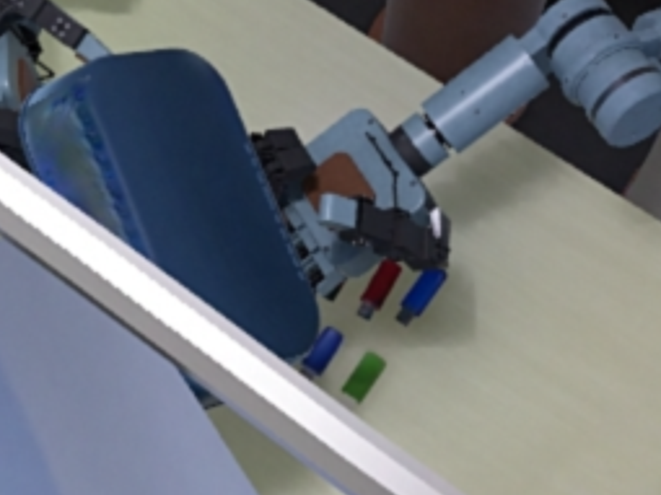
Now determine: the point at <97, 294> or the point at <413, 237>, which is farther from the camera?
The point at <413, 237> is farther.
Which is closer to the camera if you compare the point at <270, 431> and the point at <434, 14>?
The point at <270, 431> is closer to the camera.
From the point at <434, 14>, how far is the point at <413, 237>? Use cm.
About 53 cm, straight-line.
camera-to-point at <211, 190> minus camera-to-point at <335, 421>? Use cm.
by 92 cm
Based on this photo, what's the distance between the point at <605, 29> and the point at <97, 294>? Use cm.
About 105 cm, straight-line.
